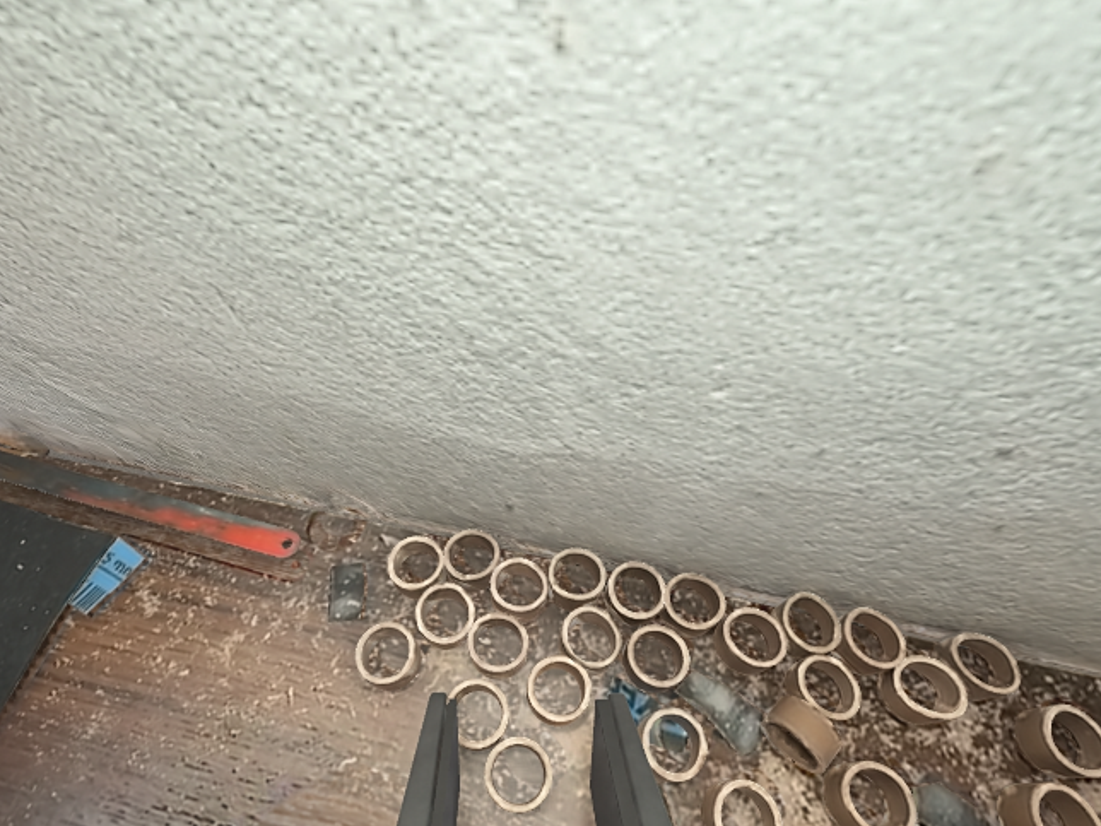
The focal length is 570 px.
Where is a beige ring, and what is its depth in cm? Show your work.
Pixel: (496, 751)
Opposite edges: (493, 800), (543, 750)
Apparent size = √((543 − 493)² + (800 − 750)²) = 71 px
Real size ≈ 2.0 cm
Depth = focal length × real size / apparent size = 570 × 2.0 / 71 = 16.1 cm
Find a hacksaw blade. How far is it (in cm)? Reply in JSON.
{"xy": [139, 507], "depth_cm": 22.6}
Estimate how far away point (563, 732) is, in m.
0.19
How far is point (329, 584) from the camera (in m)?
0.21
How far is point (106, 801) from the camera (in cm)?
17.9
